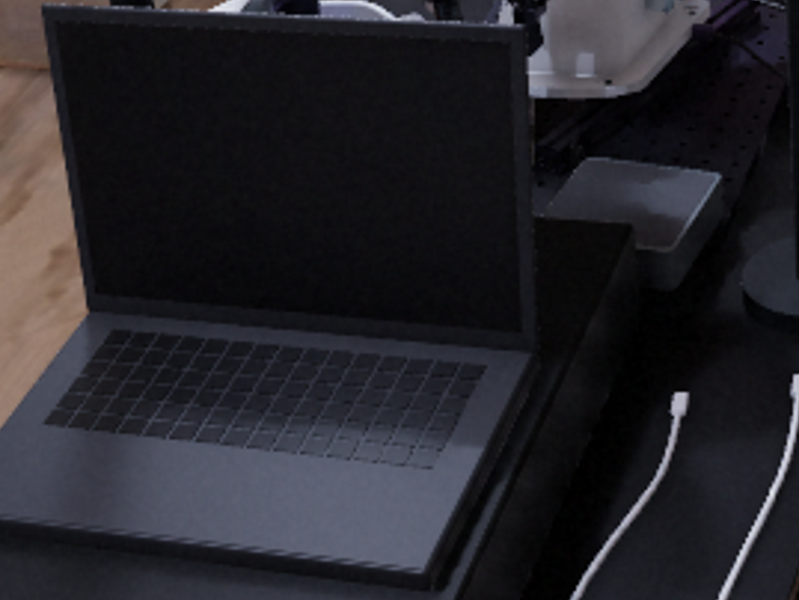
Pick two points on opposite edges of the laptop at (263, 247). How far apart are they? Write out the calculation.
Real span: about 35.9 cm
Edges: (222, 564), (295, 14)
Span in pixels = sqrt((295 - 222)^2 + (564 - 14)^2) = 555 px
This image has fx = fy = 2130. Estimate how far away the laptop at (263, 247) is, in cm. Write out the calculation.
Distance from the camera = focal length * real span / span in pixels = 2130 * 35.9 / 555 = 137.8 cm
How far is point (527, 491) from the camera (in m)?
1.383
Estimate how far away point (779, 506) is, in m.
1.438
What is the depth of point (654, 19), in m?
1.804
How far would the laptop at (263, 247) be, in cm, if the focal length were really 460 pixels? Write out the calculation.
Distance from the camera = focal length * real span / span in pixels = 460 * 35.9 / 555 = 29.8 cm
